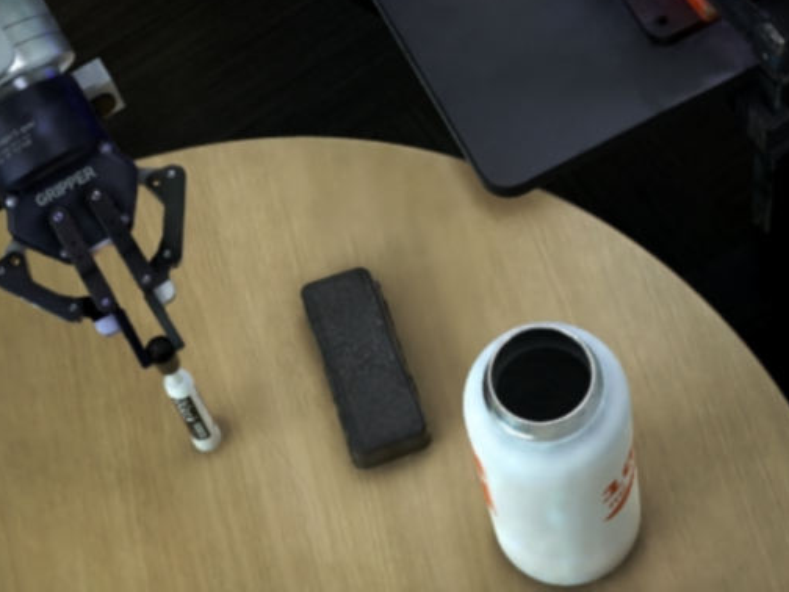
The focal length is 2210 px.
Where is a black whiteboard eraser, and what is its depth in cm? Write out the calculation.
Position in the image: (379, 392)
Endpoints: (334, 274), (395, 458)
Apparent span = sqrt((395 - 334)**2 + (458 - 274)**2) = 194 px
Real span ~ 12.8 cm
Depth = focal length * real span / apparent span = 2210 * 12.8 / 194 = 145.8 cm
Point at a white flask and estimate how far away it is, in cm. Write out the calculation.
Position in the image: (565, 431)
Endpoints: (479, 472), (633, 434)
Apparent span = sqrt((633 - 479)**2 + (472 - 434)**2) = 159 px
Real span ~ 8.8 cm
Depth = focal length * real span / apparent span = 2210 * 8.8 / 159 = 122.3 cm
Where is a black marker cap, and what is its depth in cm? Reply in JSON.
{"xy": [160, 353], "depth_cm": 129.4}
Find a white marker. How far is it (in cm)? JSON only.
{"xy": [205, 426], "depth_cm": 138.9}
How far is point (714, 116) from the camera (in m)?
2.233
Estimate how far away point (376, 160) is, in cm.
149.7
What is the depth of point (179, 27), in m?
2.359
